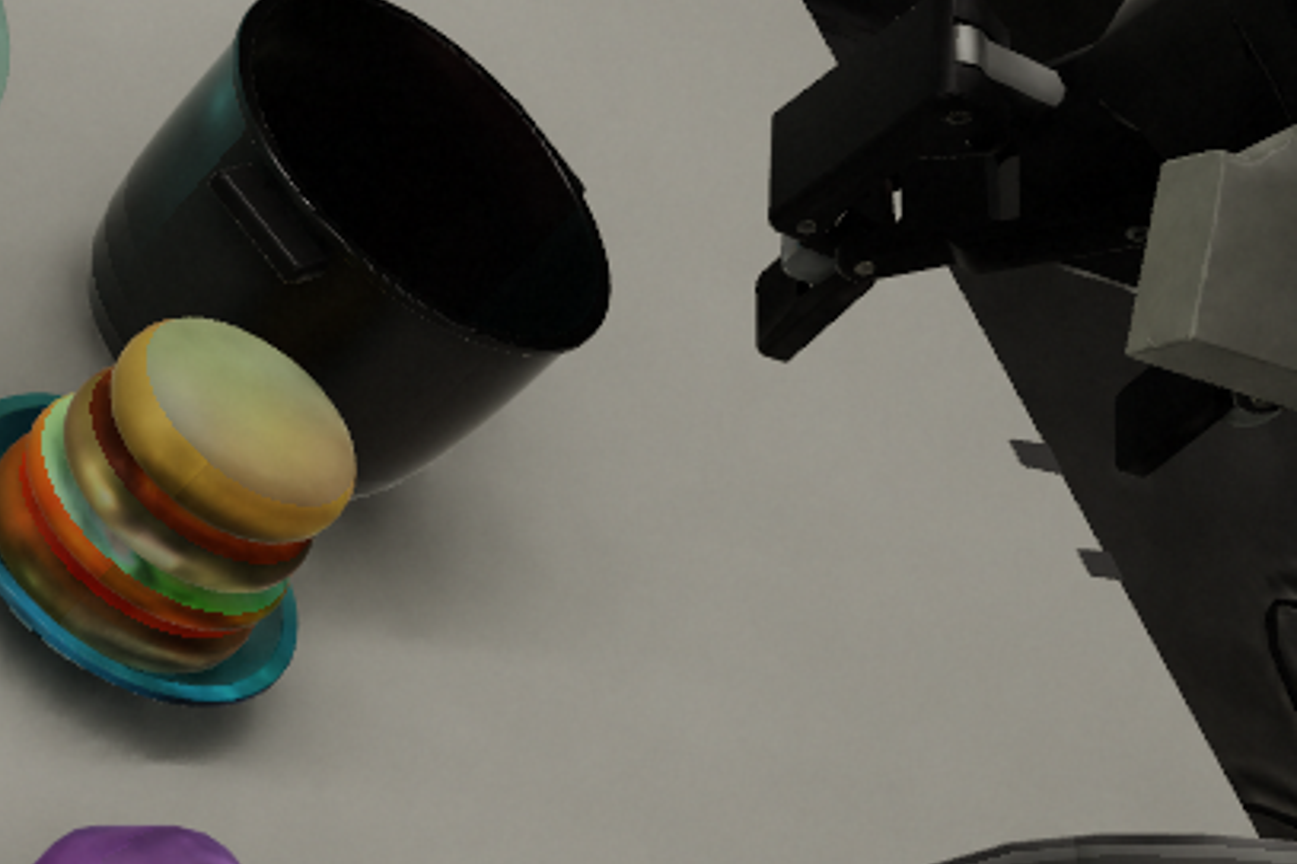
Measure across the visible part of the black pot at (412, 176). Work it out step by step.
Physical size ≈ 11.3 cm
Opposite edges: (169, 114), (528, 384)
Size in pixels = √((528 - 169)² + (384 - 114)²) = 449 px
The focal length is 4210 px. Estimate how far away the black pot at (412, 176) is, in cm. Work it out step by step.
Depth = focal length × physical size / size in pixels = 4210 × 11.3 / 449 = 106.0 cm
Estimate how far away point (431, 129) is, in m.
1.115
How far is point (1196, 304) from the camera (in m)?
0.736
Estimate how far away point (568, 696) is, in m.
1.095
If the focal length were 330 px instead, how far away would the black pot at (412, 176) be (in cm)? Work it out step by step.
Depth = focal length × physical size / size in pixels = 330 × 11.3 / 449 = 8.3 cm
